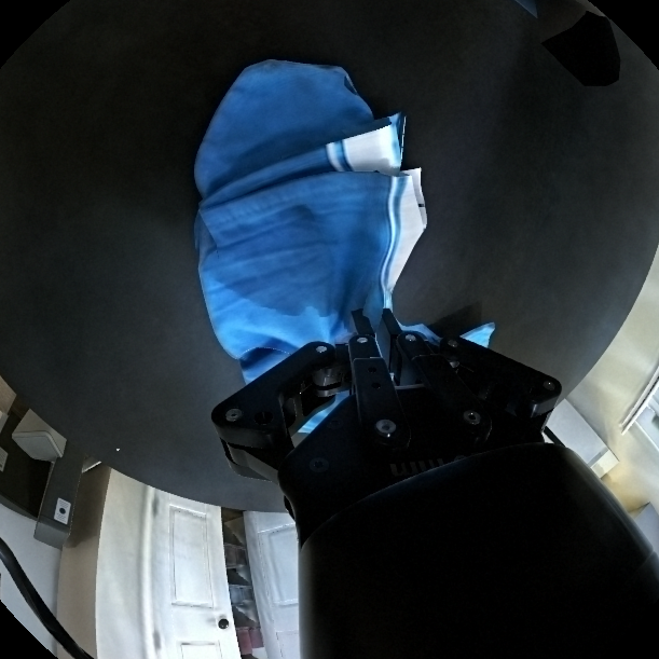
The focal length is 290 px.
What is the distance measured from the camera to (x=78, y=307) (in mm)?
153

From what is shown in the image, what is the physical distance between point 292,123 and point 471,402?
144mm

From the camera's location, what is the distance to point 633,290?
353 mm

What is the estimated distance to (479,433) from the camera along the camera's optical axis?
0.07m

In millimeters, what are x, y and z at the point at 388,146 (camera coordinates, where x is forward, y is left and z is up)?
(123, -29, 91)

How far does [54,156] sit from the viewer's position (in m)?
0.10

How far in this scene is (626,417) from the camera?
894mm

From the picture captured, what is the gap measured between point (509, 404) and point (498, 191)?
17.7 cm

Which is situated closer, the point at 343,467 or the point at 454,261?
the point at 343,467

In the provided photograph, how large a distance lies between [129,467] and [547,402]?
1.256 ft

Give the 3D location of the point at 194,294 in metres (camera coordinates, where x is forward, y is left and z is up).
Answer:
(0.177, 0.088, 0.023)

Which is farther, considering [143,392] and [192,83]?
[143,392]

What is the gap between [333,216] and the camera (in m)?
0.14

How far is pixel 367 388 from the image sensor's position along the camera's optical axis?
0.09 metres

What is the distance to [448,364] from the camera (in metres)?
0.10

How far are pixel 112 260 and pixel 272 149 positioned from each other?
12.1 cm

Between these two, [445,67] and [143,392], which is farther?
[143,392]
